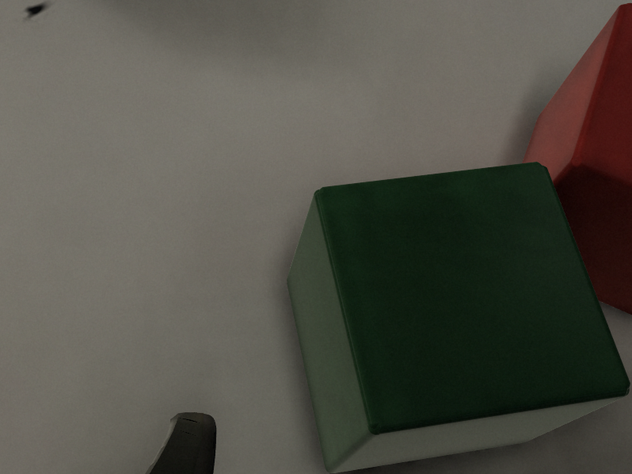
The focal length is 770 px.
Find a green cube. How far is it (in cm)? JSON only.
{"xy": [409, 282], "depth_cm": 14.6}
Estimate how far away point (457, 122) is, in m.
0.223
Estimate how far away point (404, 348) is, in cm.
14.0
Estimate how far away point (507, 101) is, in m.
0.227
